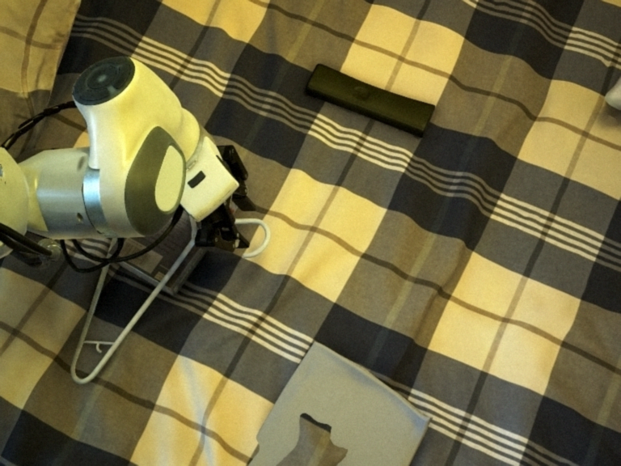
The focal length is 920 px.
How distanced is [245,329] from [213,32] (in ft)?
1.582

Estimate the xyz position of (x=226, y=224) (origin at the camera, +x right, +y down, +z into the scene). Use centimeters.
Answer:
(-10.4, -1.1, 114.5)

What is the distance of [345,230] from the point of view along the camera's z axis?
126.5 centimetres

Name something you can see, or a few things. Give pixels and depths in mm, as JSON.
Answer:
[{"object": "flat grey cloth", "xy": [365, 425], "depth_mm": 1141}, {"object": "white clothes hanger", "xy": [172, 269], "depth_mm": 1213}, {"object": "long black case", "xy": [364, 94], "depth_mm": 1356}]

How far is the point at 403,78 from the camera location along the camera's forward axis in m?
1.374

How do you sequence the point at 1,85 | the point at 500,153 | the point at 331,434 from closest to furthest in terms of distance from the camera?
the point at 331,434
the point at 1,85
the point at 500,153

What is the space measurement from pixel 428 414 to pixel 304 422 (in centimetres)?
15.8

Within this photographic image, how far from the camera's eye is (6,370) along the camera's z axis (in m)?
1.164

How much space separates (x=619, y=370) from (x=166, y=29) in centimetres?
81.9

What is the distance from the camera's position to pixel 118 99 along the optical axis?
90.2cm

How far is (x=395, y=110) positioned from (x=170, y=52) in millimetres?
354

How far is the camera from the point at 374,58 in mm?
1387

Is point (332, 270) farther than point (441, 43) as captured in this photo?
No

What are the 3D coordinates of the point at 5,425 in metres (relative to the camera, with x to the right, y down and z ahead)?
(-0.378, 0.238, 1.142)

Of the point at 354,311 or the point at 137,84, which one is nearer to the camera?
the point at 137,84

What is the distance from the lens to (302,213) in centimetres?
128.4

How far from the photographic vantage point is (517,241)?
1.272 metres

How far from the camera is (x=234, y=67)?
1.385 meters
